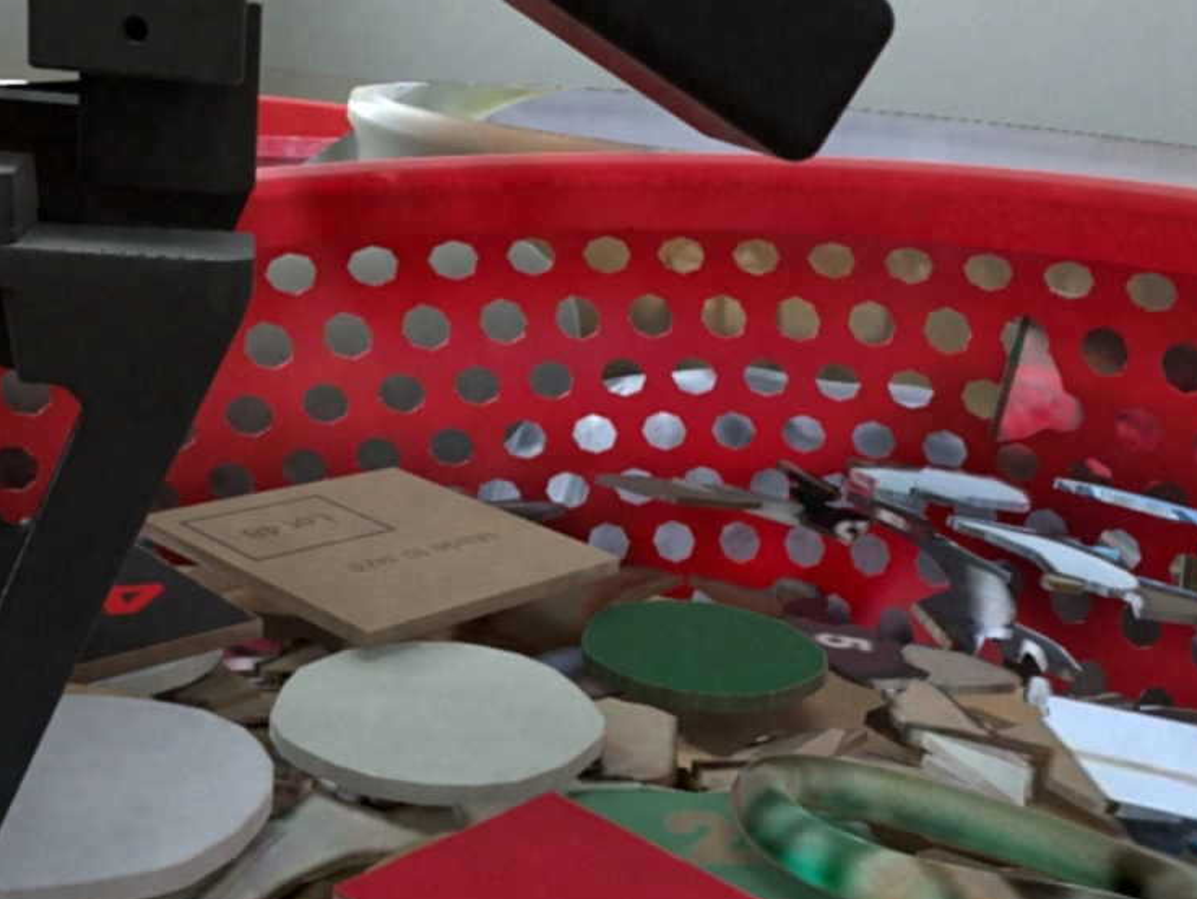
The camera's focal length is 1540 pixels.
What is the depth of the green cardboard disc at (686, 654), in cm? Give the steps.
Real size ≈ 4.9 cm
Edges: (581, 641), (826, 672)
Size in pixels = sqrt((826 - 581)^2 + (672 - 641)^2) = 247 px
Depth = focal length * real size / size in pixels = 1540 * 4.9 / 247 = 30.6 cm
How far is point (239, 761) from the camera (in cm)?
22.0
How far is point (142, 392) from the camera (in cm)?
14.9
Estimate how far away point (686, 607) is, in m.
0.337
